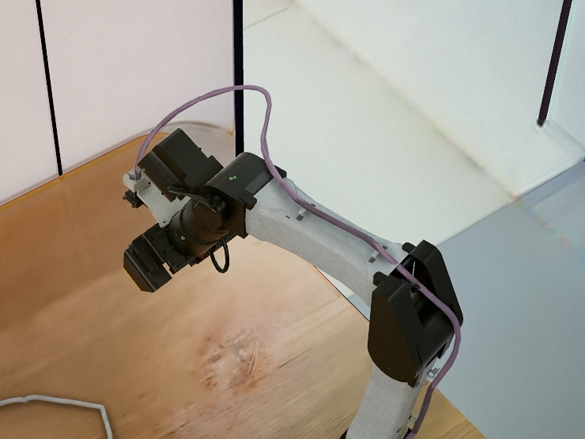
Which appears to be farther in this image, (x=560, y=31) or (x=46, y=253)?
(x=560, y=31)

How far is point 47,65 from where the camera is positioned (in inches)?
84.41

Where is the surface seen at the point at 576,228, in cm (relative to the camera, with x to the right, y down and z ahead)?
(60.9, 2.0, 324.6)

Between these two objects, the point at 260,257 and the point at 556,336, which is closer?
the point at 260,257

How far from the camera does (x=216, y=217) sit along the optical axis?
1650mm

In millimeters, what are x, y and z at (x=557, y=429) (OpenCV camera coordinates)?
(508, 401, 2900)

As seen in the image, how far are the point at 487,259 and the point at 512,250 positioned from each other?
0.061 m

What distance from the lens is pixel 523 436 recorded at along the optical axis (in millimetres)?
2888

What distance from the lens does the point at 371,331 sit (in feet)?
5.226

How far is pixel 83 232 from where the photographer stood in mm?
2219

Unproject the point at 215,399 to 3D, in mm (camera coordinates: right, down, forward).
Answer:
(-103, 241, 2026)

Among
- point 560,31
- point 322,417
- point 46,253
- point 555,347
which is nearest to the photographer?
point 322,417

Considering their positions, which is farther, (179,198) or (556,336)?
(556,336)

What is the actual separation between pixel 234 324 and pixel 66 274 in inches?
10.14

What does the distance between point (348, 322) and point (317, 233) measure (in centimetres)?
53.4

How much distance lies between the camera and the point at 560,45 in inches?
129.99

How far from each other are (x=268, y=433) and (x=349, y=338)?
19.3cm

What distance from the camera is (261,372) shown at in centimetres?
205.7

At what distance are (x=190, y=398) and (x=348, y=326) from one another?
0.814 feet

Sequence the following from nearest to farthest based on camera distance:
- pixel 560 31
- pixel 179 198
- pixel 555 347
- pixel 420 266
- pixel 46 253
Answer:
pixel 420 266
pixel 179 198
pixel 46 253
pixel 555 347
pixel 560 31

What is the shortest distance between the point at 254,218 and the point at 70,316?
22.32 inches

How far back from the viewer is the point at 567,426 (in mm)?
2904

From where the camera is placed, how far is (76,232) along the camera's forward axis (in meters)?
2.220
